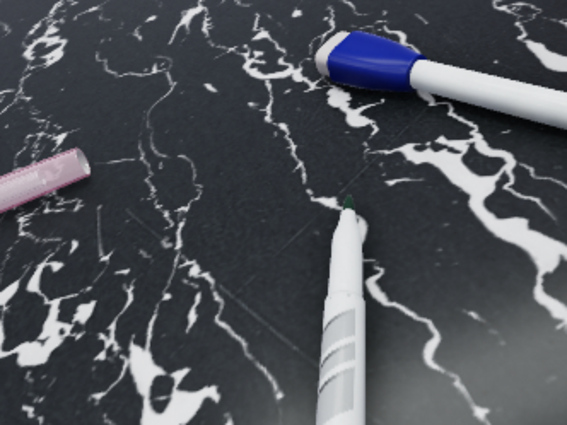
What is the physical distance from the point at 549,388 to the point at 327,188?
0.278 ft

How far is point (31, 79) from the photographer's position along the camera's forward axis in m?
0.305

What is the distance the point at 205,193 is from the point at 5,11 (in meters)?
0.282

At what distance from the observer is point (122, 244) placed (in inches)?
7.68

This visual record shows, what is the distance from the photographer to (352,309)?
0.141m

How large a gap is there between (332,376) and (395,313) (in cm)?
2.6

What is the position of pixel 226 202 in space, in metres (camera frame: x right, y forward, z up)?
(-0.018, 0.194, 0.004)

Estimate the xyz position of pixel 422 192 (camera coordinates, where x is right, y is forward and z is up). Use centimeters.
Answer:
(4.1, 17.0, 0.6)

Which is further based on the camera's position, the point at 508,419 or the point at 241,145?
the point at 241,145

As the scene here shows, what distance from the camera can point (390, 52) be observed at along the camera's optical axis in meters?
0.200

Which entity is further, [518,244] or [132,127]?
[132,127]

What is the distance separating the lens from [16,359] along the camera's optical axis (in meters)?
0.176

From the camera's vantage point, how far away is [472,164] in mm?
171

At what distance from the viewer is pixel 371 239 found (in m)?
0.164

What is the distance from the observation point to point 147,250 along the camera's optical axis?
190mm

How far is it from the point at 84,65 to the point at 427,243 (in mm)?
214

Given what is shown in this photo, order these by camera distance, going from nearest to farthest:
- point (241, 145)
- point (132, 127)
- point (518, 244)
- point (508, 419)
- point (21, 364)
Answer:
1. point (508, 419)
2. point (518, 244)
3. point (21, 364)
4. point (241, 145)
5. point (132, 127)
